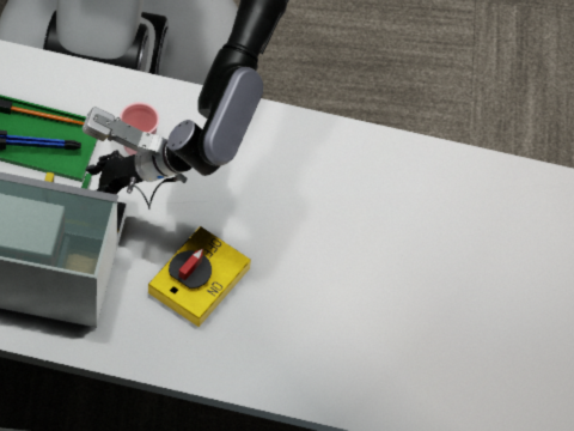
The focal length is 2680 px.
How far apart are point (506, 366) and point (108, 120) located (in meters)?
0.779

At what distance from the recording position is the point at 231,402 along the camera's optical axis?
4.385m

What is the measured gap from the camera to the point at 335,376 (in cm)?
442.3

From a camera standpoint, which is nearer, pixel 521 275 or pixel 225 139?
pixel 225 139

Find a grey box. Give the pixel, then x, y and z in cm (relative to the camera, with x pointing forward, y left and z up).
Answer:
(59, 269), at (430.6, 36.6, -8.7)

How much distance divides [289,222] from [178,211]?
0.625ft

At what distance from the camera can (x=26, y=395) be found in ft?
17.096

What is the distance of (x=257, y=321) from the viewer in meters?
4.468

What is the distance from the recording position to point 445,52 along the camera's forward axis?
18.727ft

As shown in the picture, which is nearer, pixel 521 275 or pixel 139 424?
pixel 521 275

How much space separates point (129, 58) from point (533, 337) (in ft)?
3.155

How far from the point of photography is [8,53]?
4722mm

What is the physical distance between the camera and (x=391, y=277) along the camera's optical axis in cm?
453.0

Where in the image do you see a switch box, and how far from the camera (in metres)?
[181, 286], 4.459 metres

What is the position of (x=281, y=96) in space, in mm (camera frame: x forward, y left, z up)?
(5621, 11, 249)

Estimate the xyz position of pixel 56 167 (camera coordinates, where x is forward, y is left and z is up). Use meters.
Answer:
(4.598, 0.395, 0.083)

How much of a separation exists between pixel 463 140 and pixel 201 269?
4.132ft

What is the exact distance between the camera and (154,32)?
5.219 m
